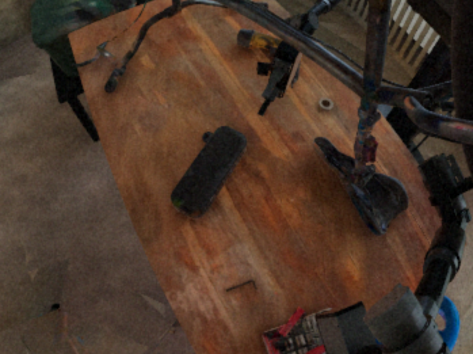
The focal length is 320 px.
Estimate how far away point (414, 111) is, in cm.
36.4
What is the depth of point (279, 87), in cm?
69.3
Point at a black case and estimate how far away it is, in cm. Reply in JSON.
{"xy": [194, 204], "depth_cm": 64.1}
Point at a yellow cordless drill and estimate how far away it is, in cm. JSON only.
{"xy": [266, 41], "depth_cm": 84.0}
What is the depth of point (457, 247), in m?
0.341
